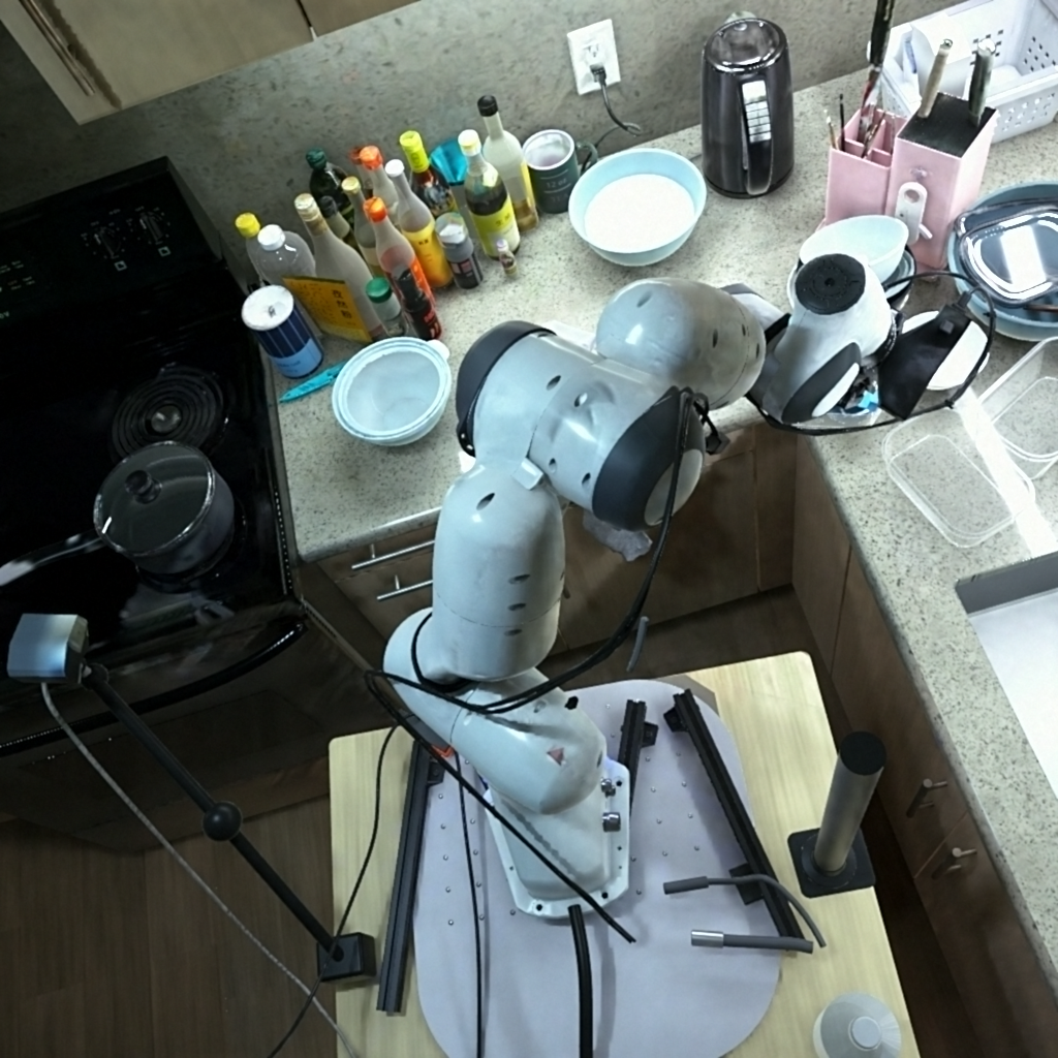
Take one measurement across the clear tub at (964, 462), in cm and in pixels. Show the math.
Physical span ≈ 12.9 cm
Opposite edges: (918, 508), (990, 442)
Span in pixels = √((990 − 918)² + (508 − 442)²) = 98 px
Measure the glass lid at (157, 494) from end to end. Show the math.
Physical span ≈ 18.9 cm
Opposite edges: (107, 545), (201, 451)
Span in pixels = √((201 − 107)² + (545 − 451)²) = 133 px
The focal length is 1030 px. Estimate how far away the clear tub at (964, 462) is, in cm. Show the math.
Depth = focal length × physical span / span in pixels = 1030 × 12.9 / 98 = 135.6 cm
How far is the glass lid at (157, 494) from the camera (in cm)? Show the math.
Depth = focal length × physical span / span in pixels = 1030 × 18.9 / 133 = 146.4 cm
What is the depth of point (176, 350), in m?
1.759
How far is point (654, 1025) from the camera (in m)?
1.190
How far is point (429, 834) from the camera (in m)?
1.346
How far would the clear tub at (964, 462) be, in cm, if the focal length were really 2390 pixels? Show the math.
Depth = focal length × physical span / span in pixels = 2390 × 12.9 / 98 = 314.6 cm
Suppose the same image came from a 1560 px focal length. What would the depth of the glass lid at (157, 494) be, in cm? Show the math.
Depth = focal length × physical span / span in pixels = 1560 × 18.9 / 133 = 221.7 cm
